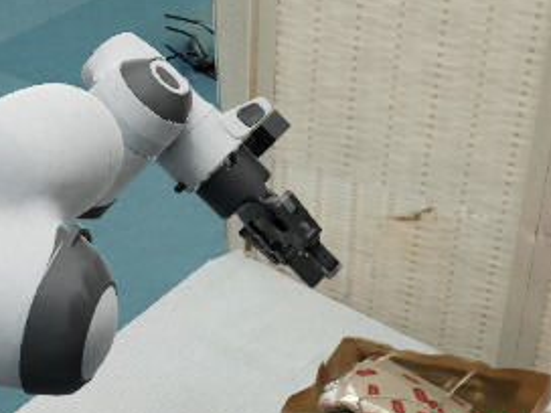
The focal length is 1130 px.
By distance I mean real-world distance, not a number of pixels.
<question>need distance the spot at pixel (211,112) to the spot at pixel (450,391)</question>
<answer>~0.44 metres.</answer>
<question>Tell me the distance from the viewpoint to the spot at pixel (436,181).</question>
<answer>~1.74 metres.</answer>
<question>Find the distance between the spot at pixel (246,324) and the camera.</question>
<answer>~1.83 metres.</answer>
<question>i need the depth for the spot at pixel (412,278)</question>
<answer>~1.85 metres.</answer>
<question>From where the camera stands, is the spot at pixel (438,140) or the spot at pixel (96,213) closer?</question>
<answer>The spot at pixel (96,213).</answer>
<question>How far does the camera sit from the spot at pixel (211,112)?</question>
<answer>~1.22 metres.</answer>
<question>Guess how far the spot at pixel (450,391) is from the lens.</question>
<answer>~1.34 metres.</answer>
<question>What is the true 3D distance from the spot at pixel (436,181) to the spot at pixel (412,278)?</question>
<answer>~0.20 metres.</answer>
